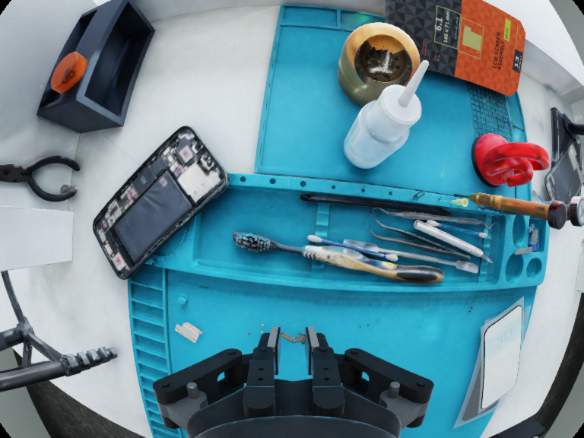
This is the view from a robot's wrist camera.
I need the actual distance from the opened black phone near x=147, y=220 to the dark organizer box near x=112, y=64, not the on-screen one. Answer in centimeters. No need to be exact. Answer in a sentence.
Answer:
From the opened black phone near x=147, y=220 to the dark organizer box near x=112, y=64 it is 21 cm.
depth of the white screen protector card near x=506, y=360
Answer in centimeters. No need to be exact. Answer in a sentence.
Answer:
The photo places the white screen protector card near x=506, y=360 at a depth of 18 cm.
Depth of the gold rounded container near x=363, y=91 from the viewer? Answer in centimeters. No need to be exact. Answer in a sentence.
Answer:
The scene depth at the gold rounded container near x=363, y=91 is 18 cm.
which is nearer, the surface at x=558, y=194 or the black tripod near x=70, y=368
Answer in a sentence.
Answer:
Between the black tripod near x=70, y=368 and the surface at x=558, y=194, the nearer to the camera turns out to be the black tripod near x=70, y=368.
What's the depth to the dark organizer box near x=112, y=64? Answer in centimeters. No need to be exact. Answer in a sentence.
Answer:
The dark organizer box near x=112, y=64 is at a depth of 20 cm.
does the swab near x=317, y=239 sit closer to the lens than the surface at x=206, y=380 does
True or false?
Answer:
false
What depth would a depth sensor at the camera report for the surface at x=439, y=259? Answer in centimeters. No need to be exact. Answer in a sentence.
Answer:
The depth of the surface at x=439, y=259 is 20 cm.
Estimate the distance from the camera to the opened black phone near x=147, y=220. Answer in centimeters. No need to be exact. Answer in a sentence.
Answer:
Relative to the camera, the opened black phone near x=147, y=220 sits at a depth of 19 cm.
